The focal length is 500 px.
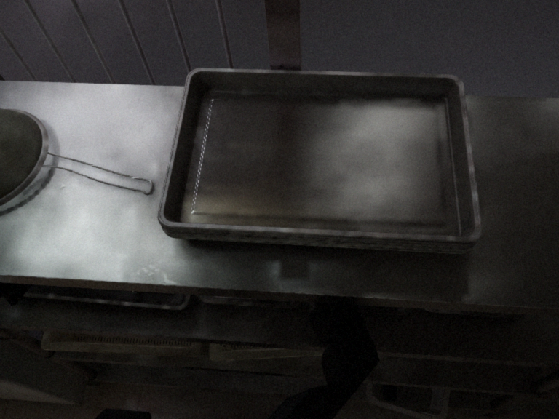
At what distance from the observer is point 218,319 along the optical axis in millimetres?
1370

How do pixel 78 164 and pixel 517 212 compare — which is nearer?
pixel 517 212

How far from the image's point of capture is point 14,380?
1718 mm

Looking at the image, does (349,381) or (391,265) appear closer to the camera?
(391,265)

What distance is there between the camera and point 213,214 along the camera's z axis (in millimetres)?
983

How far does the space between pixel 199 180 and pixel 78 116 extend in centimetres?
38.4

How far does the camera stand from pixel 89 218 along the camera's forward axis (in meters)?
1.044

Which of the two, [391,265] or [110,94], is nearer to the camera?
[391,265]

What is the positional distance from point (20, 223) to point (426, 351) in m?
1.025

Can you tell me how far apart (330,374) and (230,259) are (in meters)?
0.350

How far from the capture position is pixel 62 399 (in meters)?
2.085

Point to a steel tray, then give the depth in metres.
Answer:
(295,147), 1.048 metres

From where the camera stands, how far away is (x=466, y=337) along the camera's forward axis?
1316 mm

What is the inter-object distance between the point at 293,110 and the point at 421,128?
27.6cm

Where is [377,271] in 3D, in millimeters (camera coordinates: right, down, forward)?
(190, 121, 963)

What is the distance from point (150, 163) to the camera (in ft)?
3.620

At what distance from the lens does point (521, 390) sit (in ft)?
5.409

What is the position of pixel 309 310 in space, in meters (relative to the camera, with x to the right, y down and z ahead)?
(0.083, 0.280, 1.369)
